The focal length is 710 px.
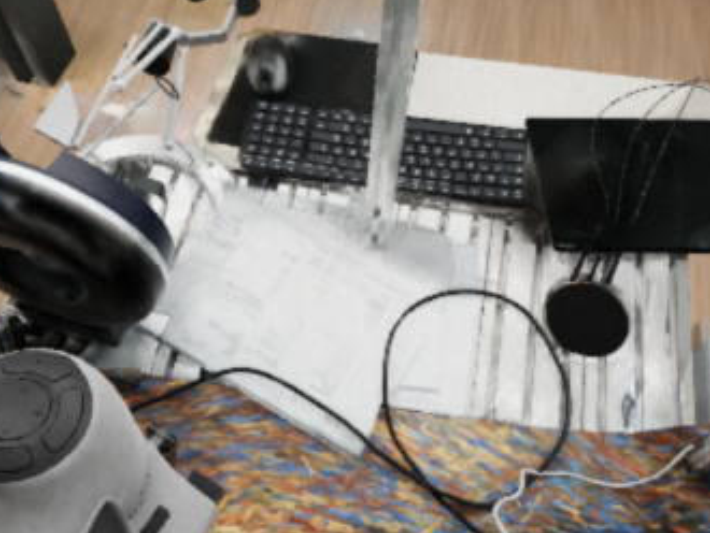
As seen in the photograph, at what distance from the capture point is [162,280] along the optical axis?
700mm

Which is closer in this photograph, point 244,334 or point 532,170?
point 244,334

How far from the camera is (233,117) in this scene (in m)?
0.996

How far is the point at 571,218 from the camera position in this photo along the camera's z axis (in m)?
0.886

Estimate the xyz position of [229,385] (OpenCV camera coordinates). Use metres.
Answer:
(-0.142, 0.133, 0.786)

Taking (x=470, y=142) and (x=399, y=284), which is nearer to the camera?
(x=399, y=284)

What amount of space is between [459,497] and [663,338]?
1.025 feet

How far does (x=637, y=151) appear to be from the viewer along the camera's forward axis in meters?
0.953

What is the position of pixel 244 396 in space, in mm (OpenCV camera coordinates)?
(-124, 144, 779)

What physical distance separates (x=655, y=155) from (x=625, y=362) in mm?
304

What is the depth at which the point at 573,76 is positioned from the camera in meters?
1.054

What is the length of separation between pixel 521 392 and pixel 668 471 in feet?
0.532

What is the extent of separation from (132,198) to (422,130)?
45.0 centimetres

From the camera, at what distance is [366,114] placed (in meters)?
0.981

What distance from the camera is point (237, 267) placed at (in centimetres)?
84.9

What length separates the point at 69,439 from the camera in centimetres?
32.8

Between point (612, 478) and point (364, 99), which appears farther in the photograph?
point (364, 99)
